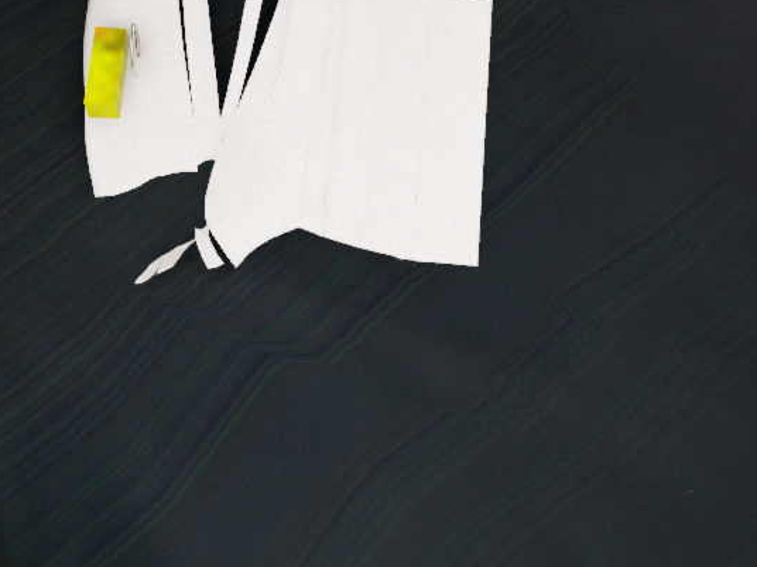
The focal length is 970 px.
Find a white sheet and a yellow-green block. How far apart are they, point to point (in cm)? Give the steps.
White sheet: pixel (444, 110), depth ~ 39.9 cm
Yellow-green block: pixel (115, 62), depth ~ 37.3 cm
Difference across the image ~ 12.8 cm
Depth difference = 39.9 - 37.3 = 2.6 cm
Straight-line distance = sqrt(difference across the image**2 + depth difference**2) = sqrt(12.8**2 + 2.6**2) = 13.1 cm
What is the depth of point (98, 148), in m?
0.38
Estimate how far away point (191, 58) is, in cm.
38.3
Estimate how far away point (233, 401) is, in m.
0.36
